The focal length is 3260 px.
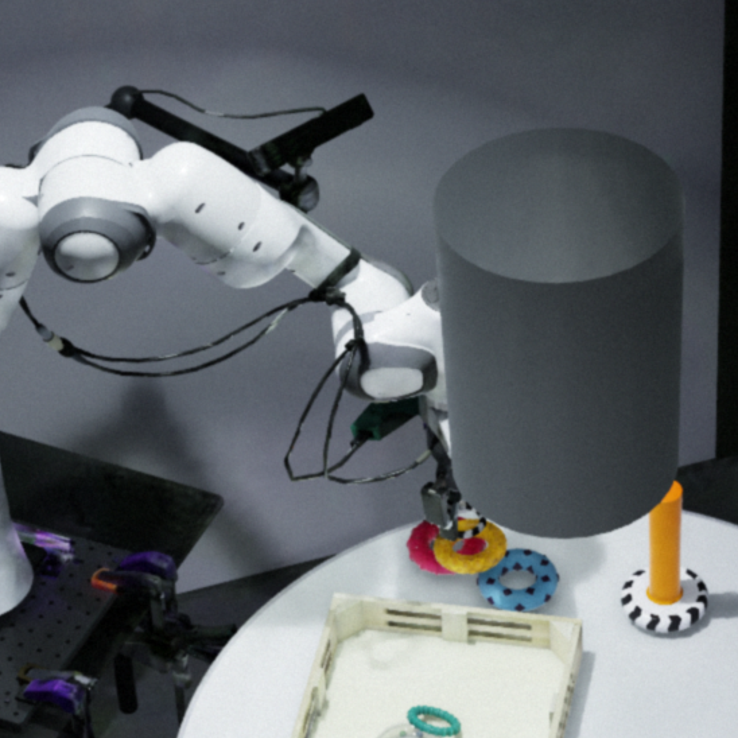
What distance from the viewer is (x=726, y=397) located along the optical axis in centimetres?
557.2

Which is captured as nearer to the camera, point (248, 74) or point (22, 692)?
point (22, 692)

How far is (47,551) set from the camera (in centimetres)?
397.4

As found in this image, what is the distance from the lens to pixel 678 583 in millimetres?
3855

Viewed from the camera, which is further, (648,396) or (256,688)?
(256,688)

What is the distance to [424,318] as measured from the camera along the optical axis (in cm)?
365.2

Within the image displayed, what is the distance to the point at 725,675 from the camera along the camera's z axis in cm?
380.7

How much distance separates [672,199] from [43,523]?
220.5 centimetres

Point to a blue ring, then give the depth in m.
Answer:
[500,598], 3.890 m

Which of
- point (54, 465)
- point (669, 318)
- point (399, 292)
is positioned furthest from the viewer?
point (54, 465)

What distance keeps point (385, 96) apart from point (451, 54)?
0.389 ft

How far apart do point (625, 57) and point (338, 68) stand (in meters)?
0.469

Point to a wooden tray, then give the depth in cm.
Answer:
(345,711), 379.4 cm

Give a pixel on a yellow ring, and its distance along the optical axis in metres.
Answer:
[488,555], 3.909 metres

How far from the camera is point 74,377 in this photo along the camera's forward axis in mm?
5130

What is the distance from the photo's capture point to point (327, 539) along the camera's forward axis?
5510mm

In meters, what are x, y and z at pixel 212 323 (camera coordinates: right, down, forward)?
(-0.247, -0.071, 5.145)

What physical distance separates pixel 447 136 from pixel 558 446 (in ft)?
10.227

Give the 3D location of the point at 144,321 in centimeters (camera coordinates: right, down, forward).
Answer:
(-35.0, -7.5, 510.2)

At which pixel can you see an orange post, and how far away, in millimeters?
[648, 605], 3864 millimeters

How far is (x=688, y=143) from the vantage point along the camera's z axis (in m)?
5.207
